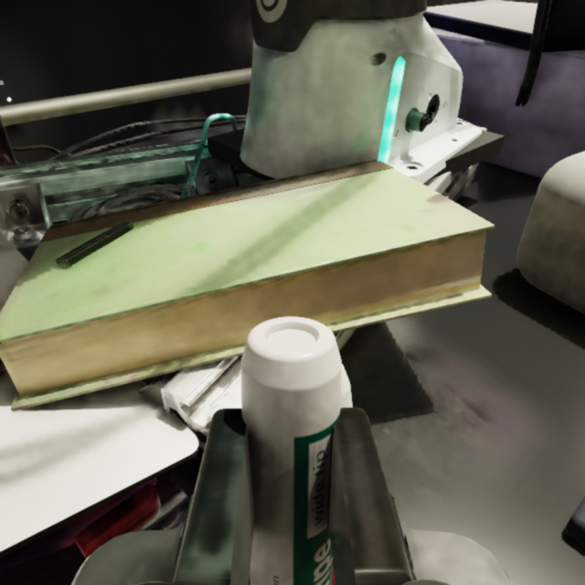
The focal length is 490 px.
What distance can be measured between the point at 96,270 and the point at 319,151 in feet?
0.599

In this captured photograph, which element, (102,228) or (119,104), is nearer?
(102,228)

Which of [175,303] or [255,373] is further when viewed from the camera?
[175,303]

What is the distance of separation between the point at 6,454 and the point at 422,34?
354mm

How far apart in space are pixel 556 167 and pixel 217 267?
23.0 centimetres

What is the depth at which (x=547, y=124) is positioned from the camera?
0.495 m

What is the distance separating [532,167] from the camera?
522mm

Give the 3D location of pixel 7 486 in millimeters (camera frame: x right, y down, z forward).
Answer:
(-98, 67, 169)

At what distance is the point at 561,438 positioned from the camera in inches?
9.78

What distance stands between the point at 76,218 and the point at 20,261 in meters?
0.077

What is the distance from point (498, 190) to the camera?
1.630 feet

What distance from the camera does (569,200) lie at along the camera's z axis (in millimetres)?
298

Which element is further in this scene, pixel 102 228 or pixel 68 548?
pixel 102 228

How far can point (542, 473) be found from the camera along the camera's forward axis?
232 millimetres

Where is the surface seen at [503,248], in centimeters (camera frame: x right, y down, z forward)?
(17.3, -3.6, 40.3)

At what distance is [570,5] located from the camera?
0.432 meters

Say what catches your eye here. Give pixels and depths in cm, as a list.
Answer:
- green book [105,329]: 19.8 cm
- dark thin bar [121,228]: 26.9 cm

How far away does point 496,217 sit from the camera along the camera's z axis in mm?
449
